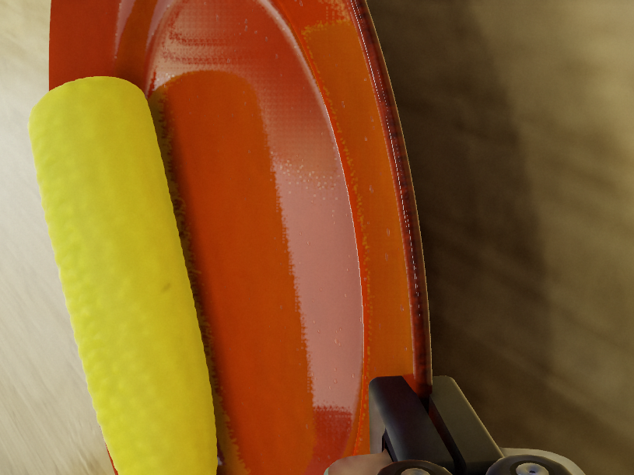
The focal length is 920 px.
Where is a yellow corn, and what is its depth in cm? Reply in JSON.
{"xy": [102, 130], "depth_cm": 29.6}
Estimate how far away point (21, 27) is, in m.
0.46
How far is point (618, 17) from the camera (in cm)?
15.7
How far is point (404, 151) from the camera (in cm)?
15.4
